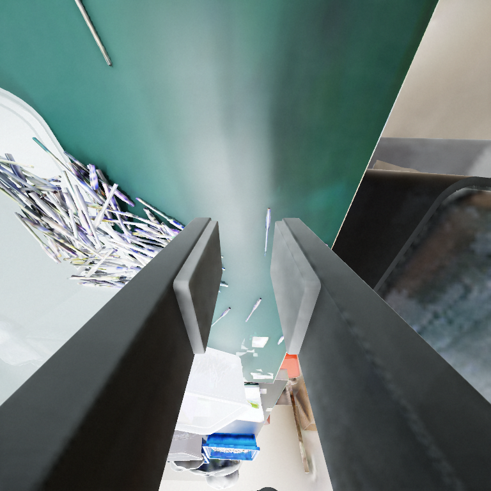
Input: Which way is the silver metal pin at (95, 34) from the hand, and how far along each of the hand's axes (centimeters)?
Output: 9 left, 10 up and 8 forward
Input: Should the TCP slide left or right to align with pixel (131, 38)?
Output: left
Input: How far must I translate sideways so my jaws align with pixel (307, 94) (centimeters)?
Output: 4 right
Input: what correction lines the end effector up with pixel (226, 204)? horizontal and vertical
Report lengths in centimeters.
Output: 2 left and 0 up
Input: How far forward is pixel (307, 94), measured from the fingertips along where the gripper points (centimeters)?
Output: 8
